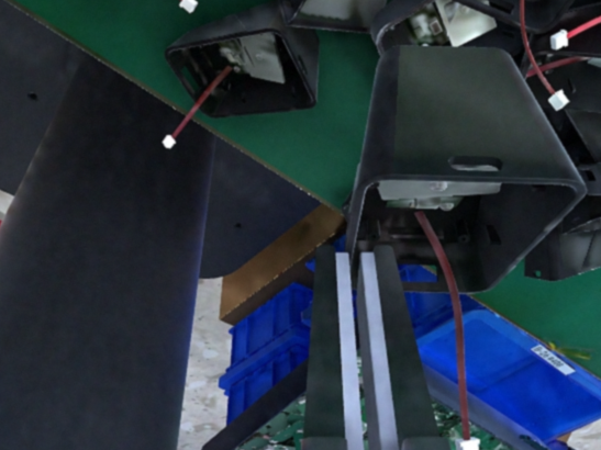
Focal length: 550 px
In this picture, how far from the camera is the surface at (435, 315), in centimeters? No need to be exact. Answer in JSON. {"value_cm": 68}
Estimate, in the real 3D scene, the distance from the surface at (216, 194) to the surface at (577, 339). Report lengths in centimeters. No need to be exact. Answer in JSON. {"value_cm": 50}
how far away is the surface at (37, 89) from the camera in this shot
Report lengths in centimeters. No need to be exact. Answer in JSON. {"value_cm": 66}
